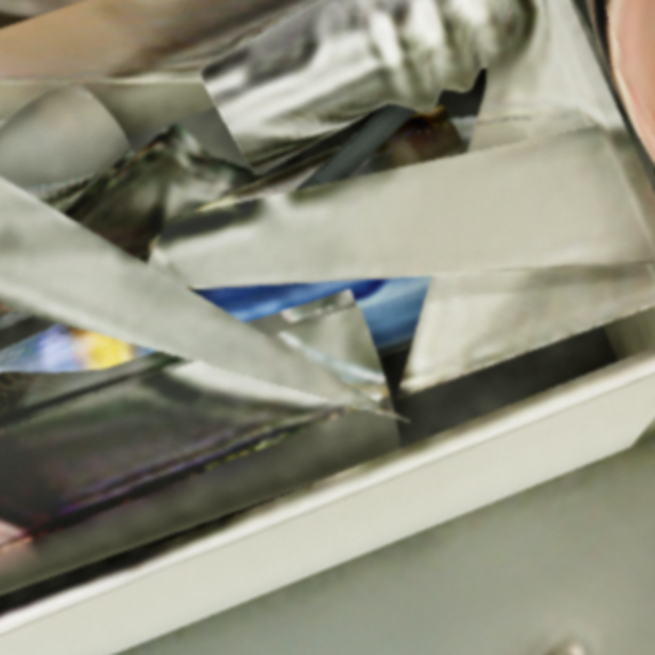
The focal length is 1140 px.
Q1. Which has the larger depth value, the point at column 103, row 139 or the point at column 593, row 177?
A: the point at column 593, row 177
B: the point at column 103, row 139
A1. B

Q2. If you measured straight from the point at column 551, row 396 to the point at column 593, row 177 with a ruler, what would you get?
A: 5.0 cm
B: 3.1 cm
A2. B

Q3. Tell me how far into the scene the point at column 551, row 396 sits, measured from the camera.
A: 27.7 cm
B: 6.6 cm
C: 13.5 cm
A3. C

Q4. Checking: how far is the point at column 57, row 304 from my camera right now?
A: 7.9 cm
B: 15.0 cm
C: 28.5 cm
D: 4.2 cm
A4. B

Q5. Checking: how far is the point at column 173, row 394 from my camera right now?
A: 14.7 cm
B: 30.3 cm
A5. A

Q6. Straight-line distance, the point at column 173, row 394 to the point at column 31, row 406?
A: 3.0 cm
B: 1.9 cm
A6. B

